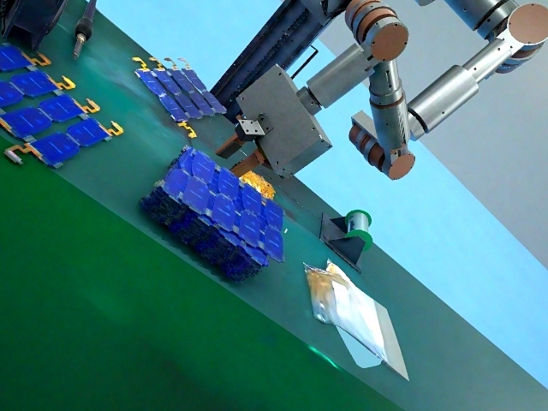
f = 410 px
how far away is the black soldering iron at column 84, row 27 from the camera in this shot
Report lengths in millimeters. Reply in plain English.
Approximately 614 mm.
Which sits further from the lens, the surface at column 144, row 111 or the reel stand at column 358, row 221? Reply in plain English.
The reel stand at column 358, row 221, it's more distant.
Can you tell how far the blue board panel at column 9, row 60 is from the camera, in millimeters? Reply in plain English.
Roughly 504 mm.
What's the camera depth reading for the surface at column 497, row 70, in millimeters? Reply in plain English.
Somewhere near 932 mm.
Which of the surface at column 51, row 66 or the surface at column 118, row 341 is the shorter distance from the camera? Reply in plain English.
Looks like the surface at column 118, row 341.
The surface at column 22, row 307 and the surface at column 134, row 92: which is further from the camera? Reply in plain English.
The surface at column 134, row 92 is the farther one.
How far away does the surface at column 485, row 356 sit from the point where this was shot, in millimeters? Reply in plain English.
991 mm from the camera.
